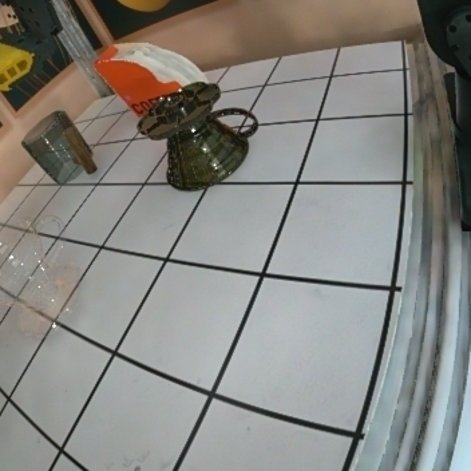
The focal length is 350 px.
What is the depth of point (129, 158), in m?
0.507
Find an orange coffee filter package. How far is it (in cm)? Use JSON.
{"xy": [122, 82], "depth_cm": 53.5}
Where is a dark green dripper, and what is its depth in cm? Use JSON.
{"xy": [200, 158], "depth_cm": 36.8}
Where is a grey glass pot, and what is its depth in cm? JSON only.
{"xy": [63, 166], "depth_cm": 52.3}
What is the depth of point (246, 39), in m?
0.628
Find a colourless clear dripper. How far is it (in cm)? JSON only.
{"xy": [40, 285], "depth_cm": 30.2}
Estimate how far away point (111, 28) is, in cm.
72.4
